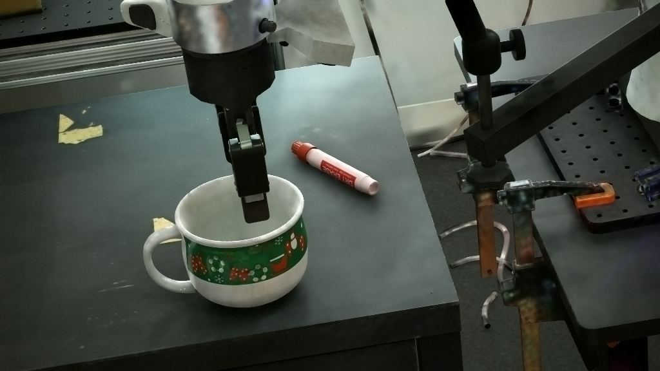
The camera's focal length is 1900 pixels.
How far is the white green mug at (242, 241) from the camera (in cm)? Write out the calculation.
True span ≈ 14.9 cm
Endpoints: (145, 243), (307, 240)
Span in pixels = sqrt((307 - 145)^2 + (243 - 240)^2) = 162 px
Depth = focal length * true span / span in pixels = 1900 * 14.9 / 162 = 174.8 cm
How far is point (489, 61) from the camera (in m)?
1.170
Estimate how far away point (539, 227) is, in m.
1.829
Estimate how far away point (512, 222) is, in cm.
319.8
